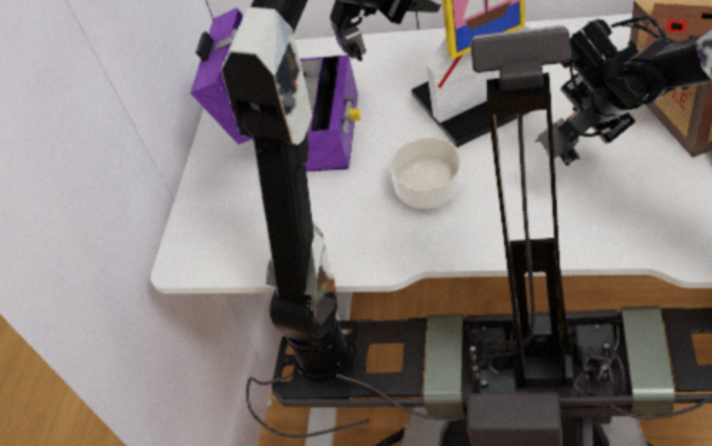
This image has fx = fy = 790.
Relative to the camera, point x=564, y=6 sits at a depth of 1.47 meters.
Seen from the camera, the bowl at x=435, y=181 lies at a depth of 1.28 meters.
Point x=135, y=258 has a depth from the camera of 1.27 meters.
